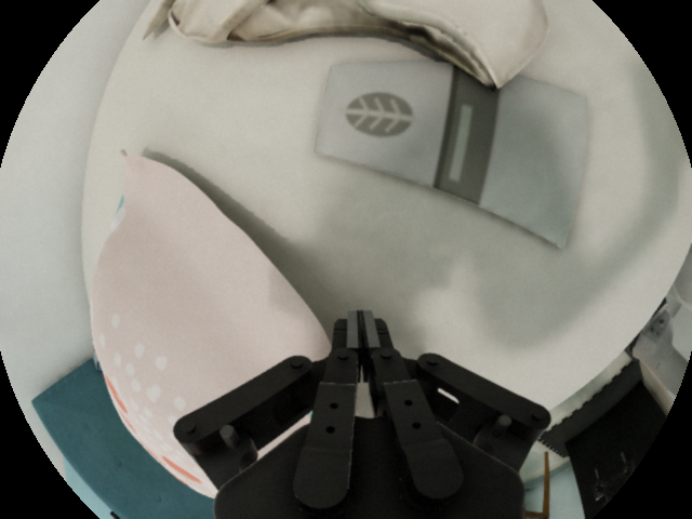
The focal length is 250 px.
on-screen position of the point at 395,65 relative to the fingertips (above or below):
above
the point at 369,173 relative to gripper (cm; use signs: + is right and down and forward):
+0.9, -8.6, +6.4
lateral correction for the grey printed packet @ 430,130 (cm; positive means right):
+4.9
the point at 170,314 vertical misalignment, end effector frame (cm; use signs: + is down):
+1.6
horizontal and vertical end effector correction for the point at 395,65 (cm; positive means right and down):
+2.7, -16.8
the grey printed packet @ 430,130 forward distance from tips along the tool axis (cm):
4.6
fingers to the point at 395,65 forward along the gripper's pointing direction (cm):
5.3
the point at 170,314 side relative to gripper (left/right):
left
